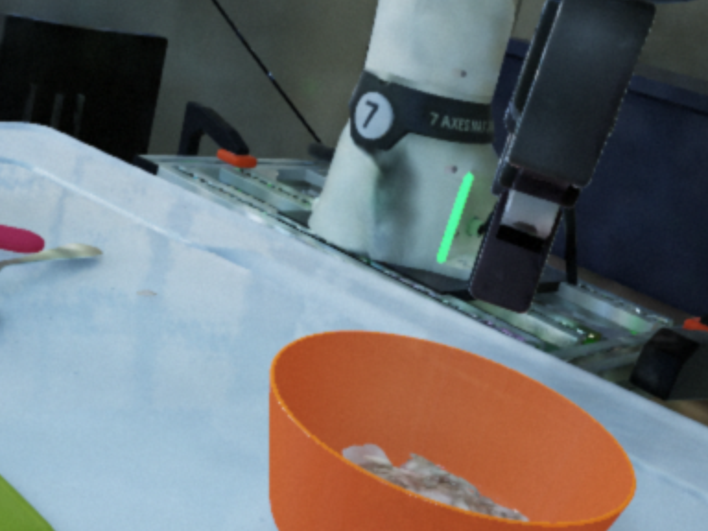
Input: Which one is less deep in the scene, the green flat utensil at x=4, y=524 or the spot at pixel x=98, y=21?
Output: The green flat utensil at x=4, y=524, by the look of it.
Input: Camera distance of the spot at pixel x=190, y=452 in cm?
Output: About 36.0 centimeters.
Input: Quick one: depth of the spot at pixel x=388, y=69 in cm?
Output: It's roughly 84.1 centimeters from the lens.
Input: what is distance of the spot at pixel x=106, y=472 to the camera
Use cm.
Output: Maybe 33.4 centimeters.
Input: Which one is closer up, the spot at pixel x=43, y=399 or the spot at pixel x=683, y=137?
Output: The spot at pixel x=43, y=399 is closest.
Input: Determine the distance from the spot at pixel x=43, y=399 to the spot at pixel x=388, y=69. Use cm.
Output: Estimated: 53.1 centimeters.
